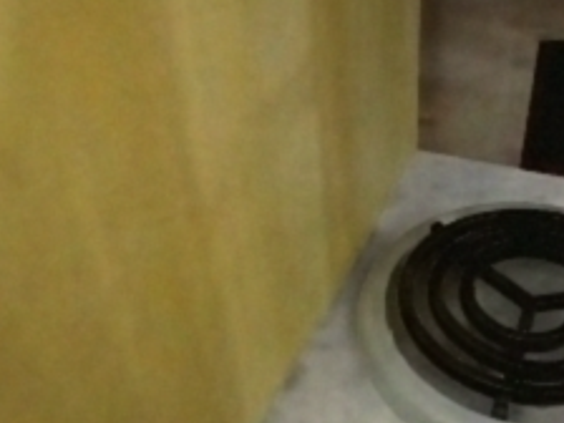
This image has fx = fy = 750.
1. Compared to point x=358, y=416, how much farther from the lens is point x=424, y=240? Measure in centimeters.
4.1
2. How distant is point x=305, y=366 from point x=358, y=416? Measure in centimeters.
3.0
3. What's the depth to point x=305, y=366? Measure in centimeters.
27.4
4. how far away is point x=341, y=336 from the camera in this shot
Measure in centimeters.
28.4
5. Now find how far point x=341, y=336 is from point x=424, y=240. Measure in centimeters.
5.1
